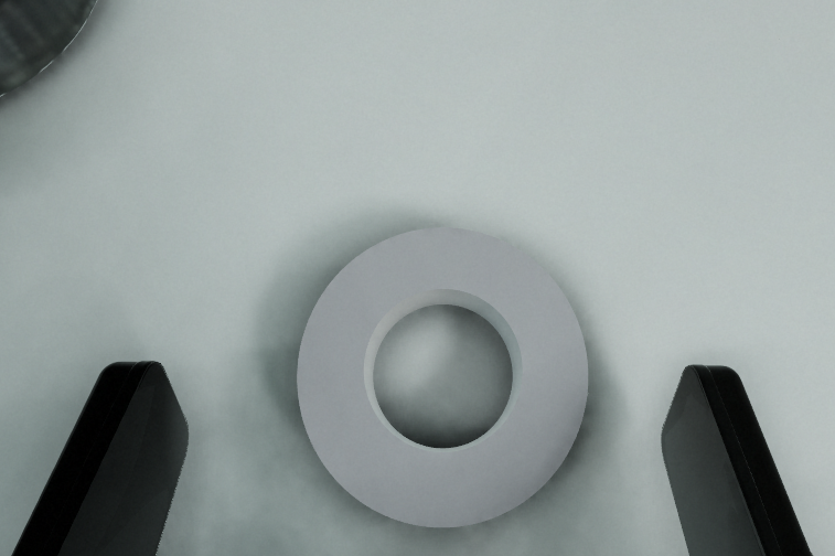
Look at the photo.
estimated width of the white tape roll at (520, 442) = 5 centimeters
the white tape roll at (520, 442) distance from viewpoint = 10 centimeters
